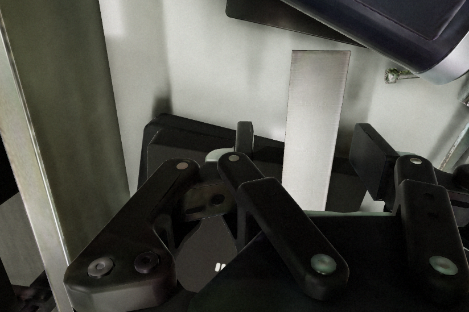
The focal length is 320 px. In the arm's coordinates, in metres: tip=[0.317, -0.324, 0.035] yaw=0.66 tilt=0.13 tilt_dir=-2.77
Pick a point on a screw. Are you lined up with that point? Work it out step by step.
Screw: pixel (389, 78)
Going straight down, the gripper lands at: (299, 114)
Error right in the picture ≈ 0.046 m
Error up in the picture ≈ 0.026 m
Picture right, in the arm's axes = (cos(yaw), sin(yaw)) = (cos(0.66), sin(0.66)) = (0.790, 0.613)
Picture up, in the arm's axes = (-sin(yaw), cos(yaw)) = (-0.613, 0.790)
Move = error right × picture right + error up × picture up = 0.046 × (0.790, 0.613) + 0.026 × (-0.613, 0.790) = (0.020, 0.049) m
New position = tip + move = (0.317, -0.324) + (0.020, 0.049) = (0.337, -0.275) m
Length of the move = √(0.020² + 0.049²) = 0.053 m
Lined up (within 0.02 m)? 0.053 ≥ 0.02, so no
